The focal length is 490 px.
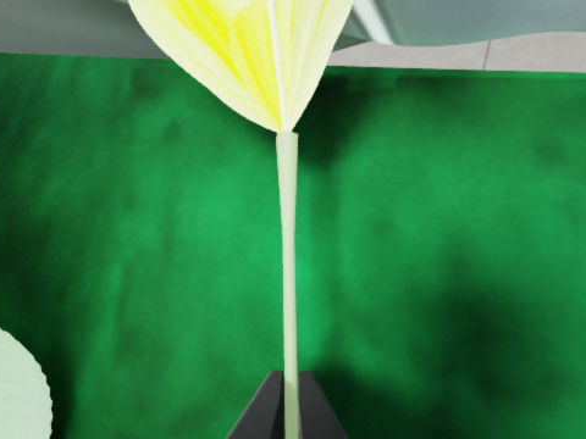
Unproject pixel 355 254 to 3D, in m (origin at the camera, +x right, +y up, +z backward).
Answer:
(0.019, -0.011, -0.152)

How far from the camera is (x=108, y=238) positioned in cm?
17.6

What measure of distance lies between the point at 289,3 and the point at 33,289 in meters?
0.135

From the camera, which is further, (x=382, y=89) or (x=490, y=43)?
(x=490, y=43)

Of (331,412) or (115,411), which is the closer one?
(331,412)

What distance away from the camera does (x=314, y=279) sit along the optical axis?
0.499 feet

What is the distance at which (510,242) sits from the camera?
143 mm

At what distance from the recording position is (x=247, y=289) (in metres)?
0.156

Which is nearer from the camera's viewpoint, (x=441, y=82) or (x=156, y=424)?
(x=156, y=424)

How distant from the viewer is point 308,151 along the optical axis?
17.0 cm

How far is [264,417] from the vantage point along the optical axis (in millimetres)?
87

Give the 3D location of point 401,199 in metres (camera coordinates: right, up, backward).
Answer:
(0.034, 0.006, -0.155)

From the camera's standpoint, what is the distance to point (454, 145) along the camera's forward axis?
0.517ft

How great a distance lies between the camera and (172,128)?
0.188 m

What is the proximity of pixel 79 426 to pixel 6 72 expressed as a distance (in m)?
0.167

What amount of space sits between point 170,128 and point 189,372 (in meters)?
0.092
